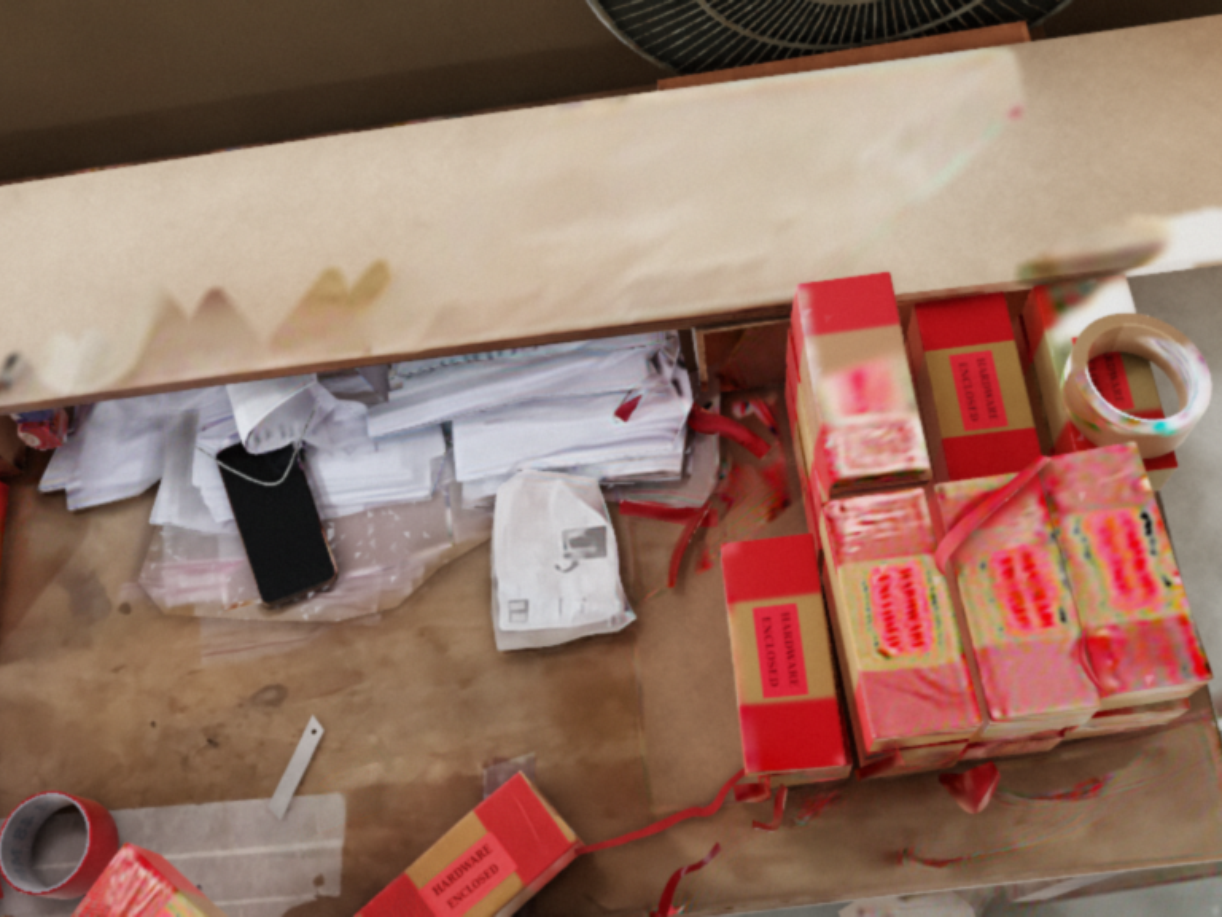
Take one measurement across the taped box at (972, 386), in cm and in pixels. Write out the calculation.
Actual span ~ 9.3 cm
Edge pixels: (919, 397), (1022, 376)
Span in the image = sqrt((1022 - 919)**2 + (397 - 376)**2) = 105 px
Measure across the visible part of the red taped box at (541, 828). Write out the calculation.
Actual span ~ 9.5 cm
Edge pixels: (515, 775), (562, 869)
Span in the image = sqrt((562 - 515)**2 + (869 - 775)**2) = 105 px
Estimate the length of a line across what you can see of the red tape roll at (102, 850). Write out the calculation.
Actual span ~ 9.9 cm
Edge pixels: (25, 799), (71, 898)
Span in the image = sqrt((71 - 25)**2 + (898 - 799)**2) = 109 px
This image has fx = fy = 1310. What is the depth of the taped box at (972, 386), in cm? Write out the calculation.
Depth = focal length * actual span / span in the image = 1310 * 9.3 / 105 = 116.0 cm
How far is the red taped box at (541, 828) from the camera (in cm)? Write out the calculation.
Depth = focal length * actual span / span in the image = 1310 * 9.5 / 105 = 118.5 cm
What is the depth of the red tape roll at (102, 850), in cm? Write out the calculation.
Depth = focal length * actual span / span in the image = 1310 * 9.9 / 109 = 119.0 cm
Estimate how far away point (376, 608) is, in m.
1.257
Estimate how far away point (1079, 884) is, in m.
1.555
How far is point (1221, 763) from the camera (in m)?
1.118
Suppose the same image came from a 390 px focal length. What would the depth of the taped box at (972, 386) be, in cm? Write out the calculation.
Depth = focal length * actual span / span in the image = 390 * 9.3 / 105 = 34.5 cm
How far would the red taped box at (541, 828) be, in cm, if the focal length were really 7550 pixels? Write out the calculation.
Depth = focal length * actual span / span in the image = 7550 * 9.5 / 105 = 683.1 cm
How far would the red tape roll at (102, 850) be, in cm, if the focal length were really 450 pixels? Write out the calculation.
Depth = focal length * actual span / span in the image = 450 * 9.9 / 109 = 40.9 cm
